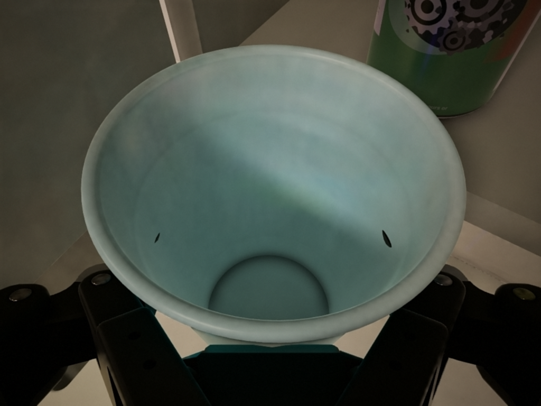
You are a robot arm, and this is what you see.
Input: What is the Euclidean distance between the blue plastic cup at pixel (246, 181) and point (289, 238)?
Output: 4.5 cm
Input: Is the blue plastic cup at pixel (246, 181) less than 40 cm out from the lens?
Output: Yes
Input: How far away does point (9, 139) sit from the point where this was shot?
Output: 13.0 cm
